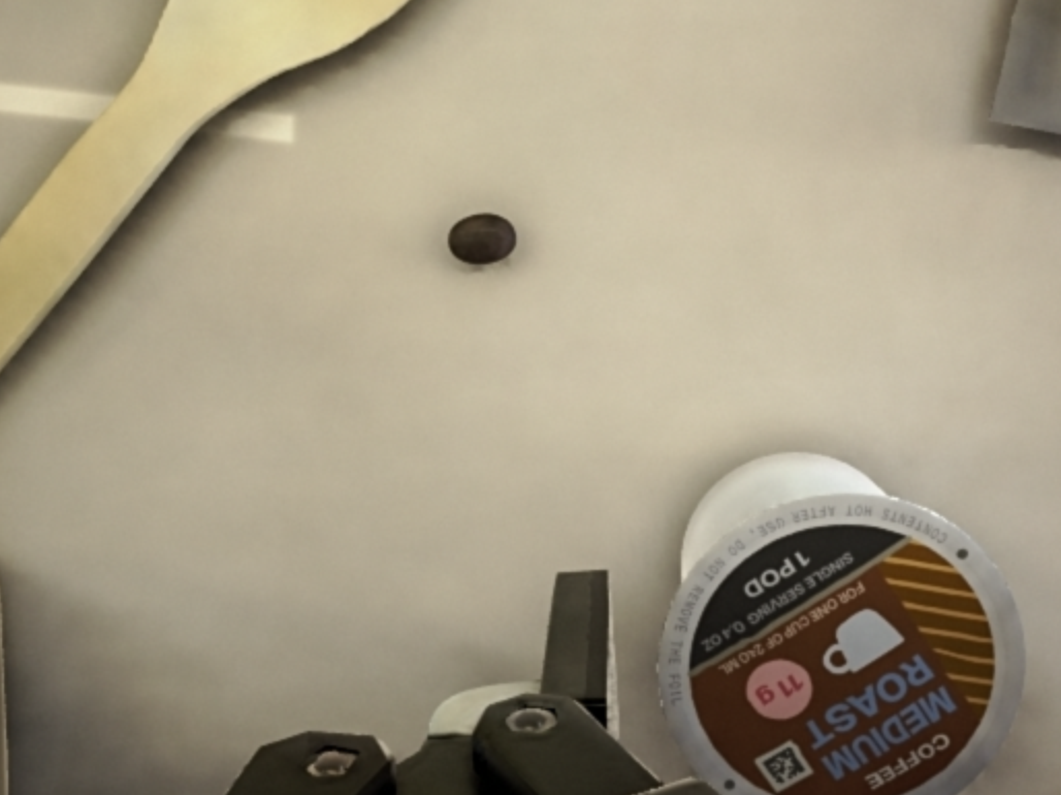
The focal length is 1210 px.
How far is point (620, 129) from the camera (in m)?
0.198
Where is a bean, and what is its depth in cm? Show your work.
Location: (481, 238)
Edges: (448, 238), (515, 238)
Apparent size = 515 - 448 = 67 px
Physical size ≈ 1.1 cm
Depth = focal length × physical size / apparent size = 1210 × 1.1 / 67 = 19.9 cm
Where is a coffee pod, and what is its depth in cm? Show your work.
Location: (783, 694)
Edges: (681, 574), (996, 750)
Apparent size = √((996 - 681)² + (750 - 574)²) = 361 px
Physical size ≈ 5.1 cm
Depth = focal length × physical size / apparent size = 1210 × 5.1 / 361 = 17.1 cm
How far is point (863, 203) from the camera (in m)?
0.200
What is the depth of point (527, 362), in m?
0.206
